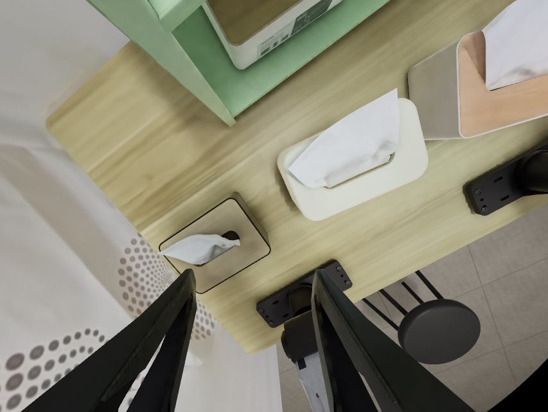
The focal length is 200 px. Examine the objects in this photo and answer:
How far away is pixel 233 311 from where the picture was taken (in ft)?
1.42

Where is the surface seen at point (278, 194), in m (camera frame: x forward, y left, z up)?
(0.371, -0.003, 0.021)

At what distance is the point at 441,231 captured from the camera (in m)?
0.42

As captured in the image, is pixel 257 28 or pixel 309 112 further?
pixel 309 112

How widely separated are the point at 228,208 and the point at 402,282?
1.46 metres

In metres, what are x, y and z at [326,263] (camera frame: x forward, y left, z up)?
(0.409, -0.100, -0.117)

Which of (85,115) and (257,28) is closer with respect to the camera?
(257,28)

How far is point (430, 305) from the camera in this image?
2.813ft

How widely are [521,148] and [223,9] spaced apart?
1.740 ft

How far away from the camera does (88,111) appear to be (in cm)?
30.1

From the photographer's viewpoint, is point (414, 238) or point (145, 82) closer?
point (145, 82)

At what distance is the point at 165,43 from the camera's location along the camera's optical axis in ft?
0.25

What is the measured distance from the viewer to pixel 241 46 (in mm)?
195

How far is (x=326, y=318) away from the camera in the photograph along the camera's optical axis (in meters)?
0.10

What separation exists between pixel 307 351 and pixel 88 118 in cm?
50.0

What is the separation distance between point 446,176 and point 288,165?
317mm

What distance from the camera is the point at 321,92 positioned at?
1.091 ft
